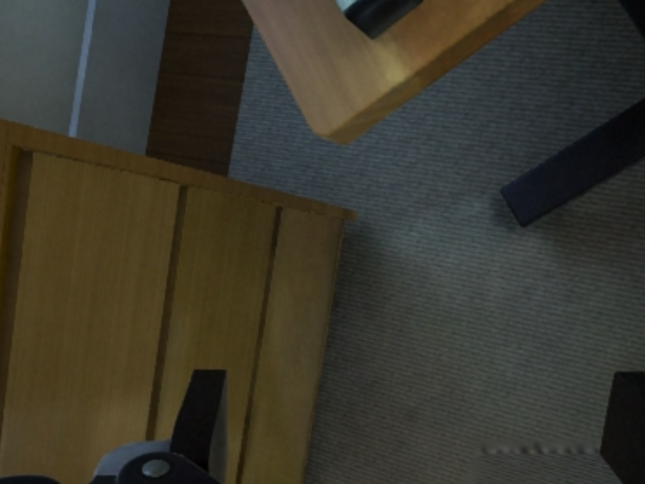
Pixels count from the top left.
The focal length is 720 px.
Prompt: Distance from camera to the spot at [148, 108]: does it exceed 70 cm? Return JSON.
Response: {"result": true}

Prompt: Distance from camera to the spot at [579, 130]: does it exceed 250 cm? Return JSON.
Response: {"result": false}

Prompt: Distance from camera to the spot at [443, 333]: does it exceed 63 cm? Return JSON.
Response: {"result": true}

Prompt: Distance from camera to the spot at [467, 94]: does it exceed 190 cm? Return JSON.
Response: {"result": false}

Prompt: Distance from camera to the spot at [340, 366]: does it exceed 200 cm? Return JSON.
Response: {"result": false}

